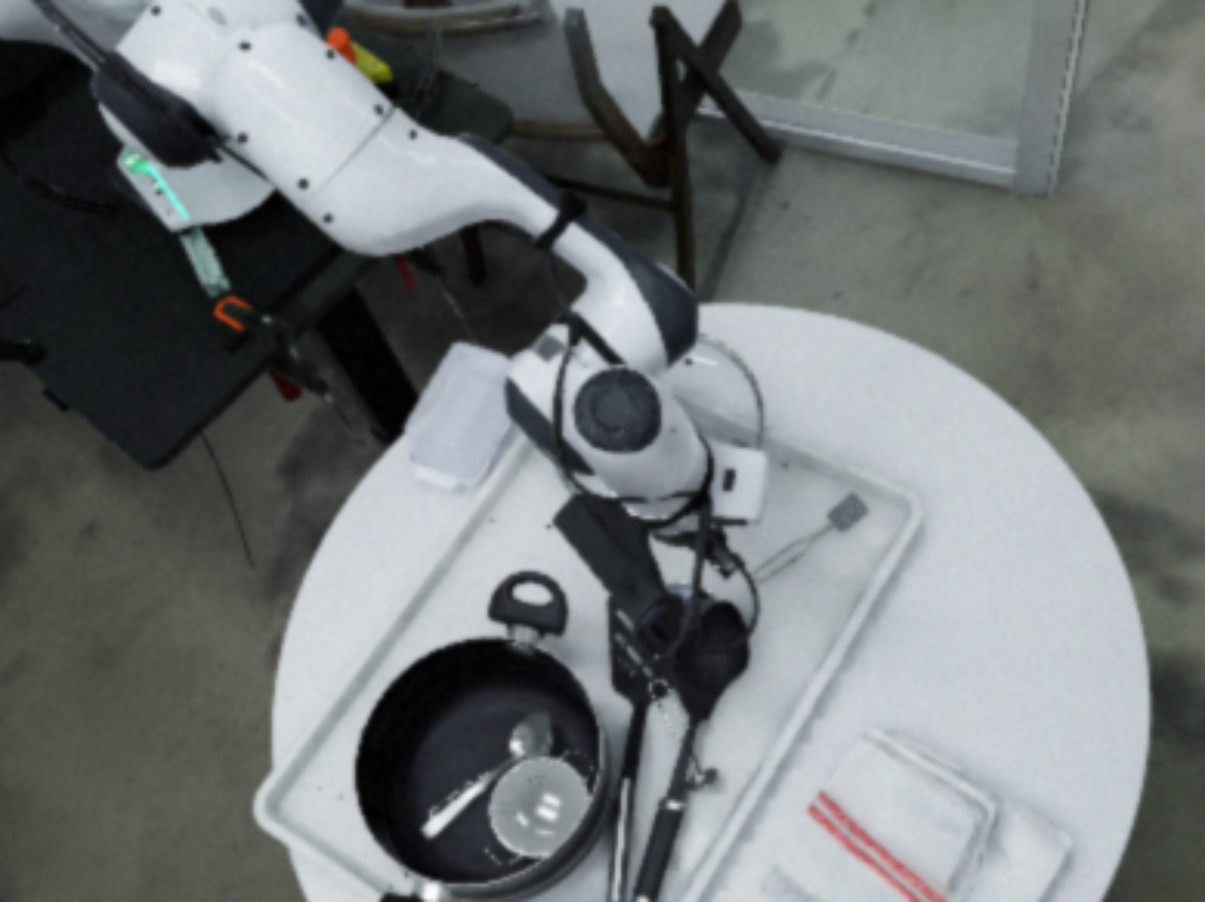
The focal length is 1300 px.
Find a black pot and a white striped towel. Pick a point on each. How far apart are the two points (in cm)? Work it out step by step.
Black pot: at (415, 749), depth ~ 134.9 cm
White striped towel: at (1030, 866), depth ~ 117.4 cm
Offset in the image plane ~ 58.5 cm
Depth offset = 134.9 - 117.4 = 17.5 cm
Distance = sqrt(offset in the image plane**2 + depth offset**2) = sqrt(58.5**2 + 17.5**2) = 61.1 cm
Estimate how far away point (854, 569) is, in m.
1.363
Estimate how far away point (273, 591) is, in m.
2.320
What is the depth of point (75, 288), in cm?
156.3
